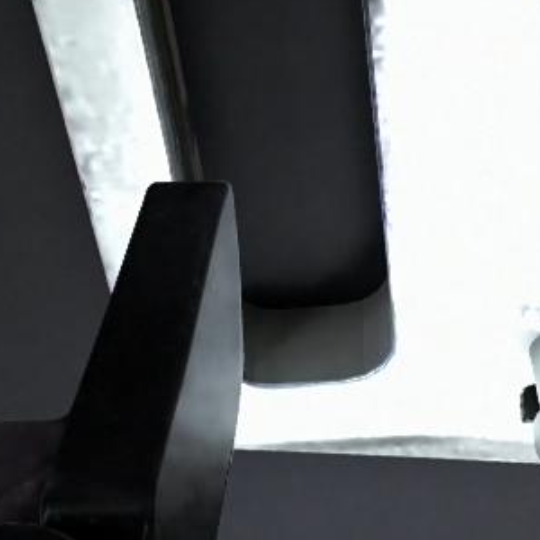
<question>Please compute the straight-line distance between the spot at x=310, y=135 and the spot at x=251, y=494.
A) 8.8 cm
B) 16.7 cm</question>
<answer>A)</answer>
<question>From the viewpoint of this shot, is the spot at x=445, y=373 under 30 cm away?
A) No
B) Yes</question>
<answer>B)</answer>
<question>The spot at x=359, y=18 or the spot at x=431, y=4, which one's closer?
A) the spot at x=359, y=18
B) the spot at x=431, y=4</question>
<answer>B)</answer>
